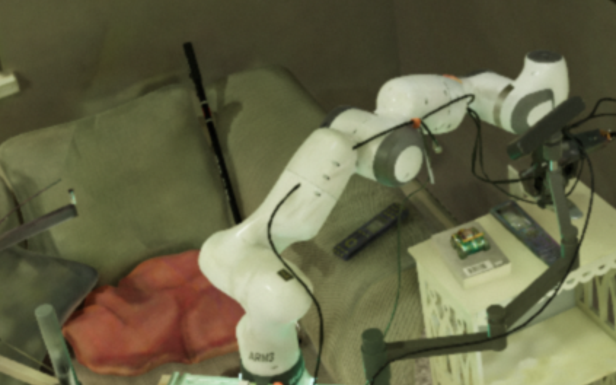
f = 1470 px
What's the camera's distance to the dark remote control seen at column 377, row 231? (Unit: meters) Return JSON. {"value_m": 3.38}
depth of point column 417, row 336
(Unit: meters) Return JSON. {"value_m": 3.40}
Looking at this photo, what's the depth of point column 492, row 355? (Unit: meters) Return JSON. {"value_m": 3.44}
Of point column 169, row 9 and point column 530, row 101, which one is farther from the camera? Return JSON. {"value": "point column 169, row 9"}
Determine whether point column 217, row 311 is located at a distance greater than 6 m from the camera. Return JSON. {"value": false}
Estimate the extra distance from the camera to point column 67, row 99 compared with point column 600, row 288. (Unit: meters) Return JSON. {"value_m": 0.64}
